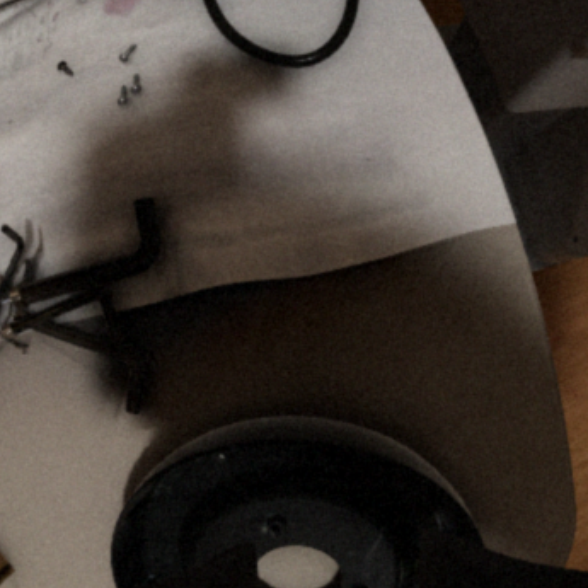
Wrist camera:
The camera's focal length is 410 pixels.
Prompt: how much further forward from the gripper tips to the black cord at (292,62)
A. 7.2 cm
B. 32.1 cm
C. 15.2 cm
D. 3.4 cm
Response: A.

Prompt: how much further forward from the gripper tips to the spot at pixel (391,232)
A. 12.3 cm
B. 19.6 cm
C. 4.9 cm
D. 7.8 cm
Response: D.

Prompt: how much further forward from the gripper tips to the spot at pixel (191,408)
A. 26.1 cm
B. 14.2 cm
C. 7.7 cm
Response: C.

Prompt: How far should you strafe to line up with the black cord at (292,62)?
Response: 1.7 cm left

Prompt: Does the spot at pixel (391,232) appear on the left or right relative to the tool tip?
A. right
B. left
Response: A.

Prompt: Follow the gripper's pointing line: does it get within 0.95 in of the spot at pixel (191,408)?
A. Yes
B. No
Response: B.

